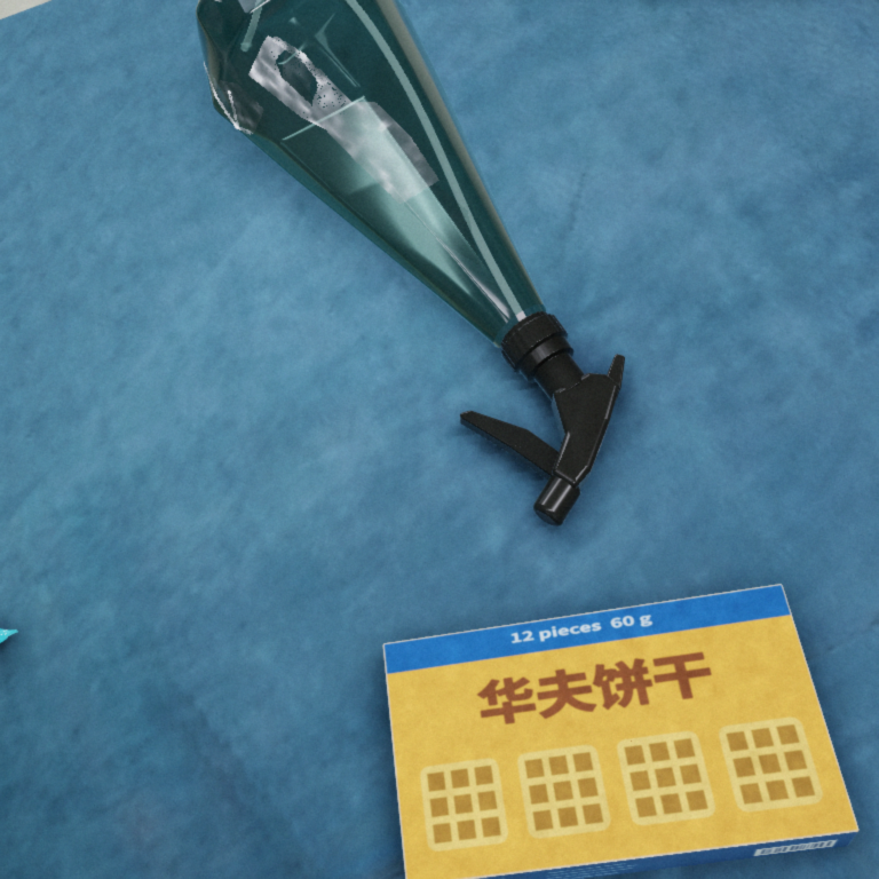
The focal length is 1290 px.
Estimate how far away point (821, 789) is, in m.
0.460
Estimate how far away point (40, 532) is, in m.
0.575
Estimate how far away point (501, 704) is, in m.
0.488
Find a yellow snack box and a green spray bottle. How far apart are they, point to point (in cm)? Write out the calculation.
Yellow snack box: pixel (515, 791), depth ≈ 47.1 cm
Green spray bottle: pixel (287, 72), depth ≈ 58.3 cm
Offset across the image ≈ 31.1 cm
Depth offset = 58.3 - 47.1 = 11.2 cm
Total distance = sqrt(offset across the image^2 + depth offset^2) = sqrt(31.1^2 + 11.2^2) = 33.1 cm
